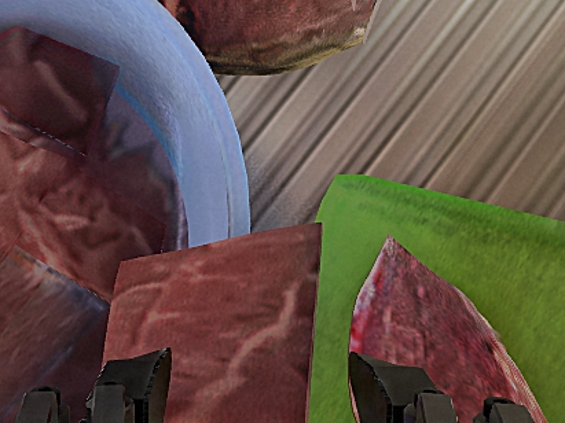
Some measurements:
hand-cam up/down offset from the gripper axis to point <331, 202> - 2.9 centimeters up
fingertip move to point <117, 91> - 6.1 centimeters to the left / 7.9 centimeters up / 14.2 centimeters forward
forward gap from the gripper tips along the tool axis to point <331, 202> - 13.9 centimeters
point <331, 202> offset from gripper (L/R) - 3.6 centimeters to the right
